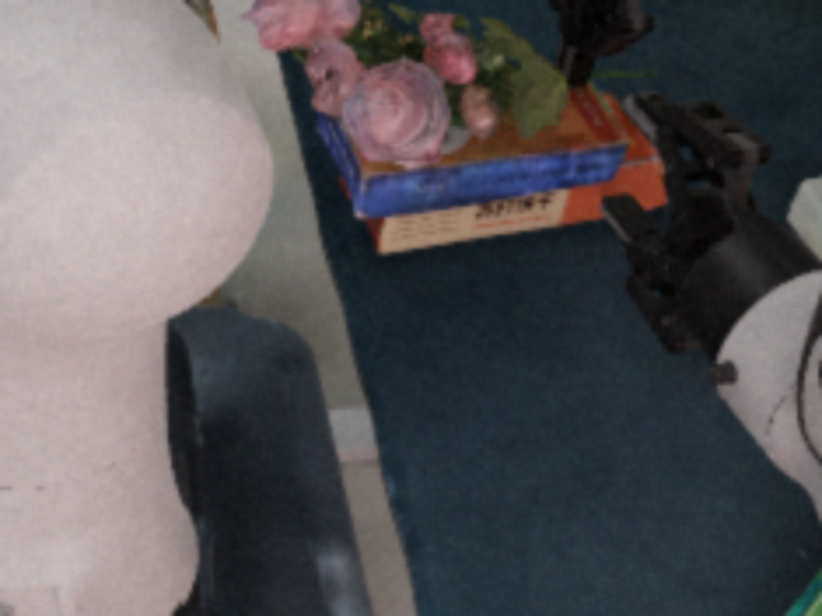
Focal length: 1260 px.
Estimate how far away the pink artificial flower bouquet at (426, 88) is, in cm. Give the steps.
Physical size: about 20.5 cm
Edges: (259, 37), (558, 128)
Size in pixels = sqrt((558 - 259)^2 + (128 - 37)^2) = 313 px
Distance = focal length * physical size / size in pixels = 1260 * 20.5 / 313 = 82.5 cm
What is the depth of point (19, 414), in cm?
49.6
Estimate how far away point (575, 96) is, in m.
0.907
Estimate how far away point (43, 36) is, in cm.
35.8
